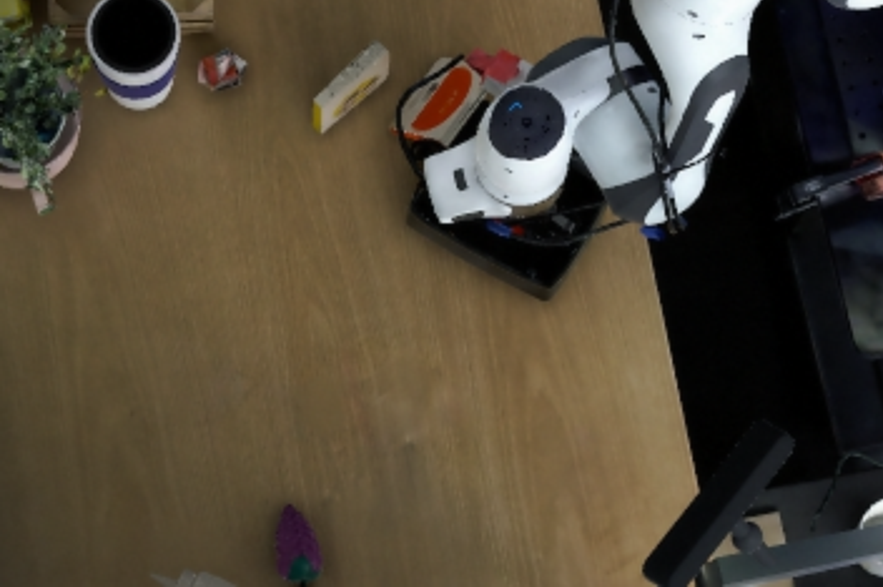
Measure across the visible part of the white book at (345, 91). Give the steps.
Physical size ≈ 10.6 cm
Endpoints: (313, 121), (388, 52)
Apparent size = √((388 - 313)² + (121 - 52)²) = 102 px
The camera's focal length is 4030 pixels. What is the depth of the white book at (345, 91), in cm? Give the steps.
Distance = focal length × physical size / apparent size = 4030 × 10.6 / 102 = 418.8 cm
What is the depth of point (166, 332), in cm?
394.8
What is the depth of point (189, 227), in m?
3.974
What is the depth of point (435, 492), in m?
3.934
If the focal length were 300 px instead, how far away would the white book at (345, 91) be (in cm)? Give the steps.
Distance = focal length × physical size / apparent size = 300 × 10.6 / 102 = 31.2 cm
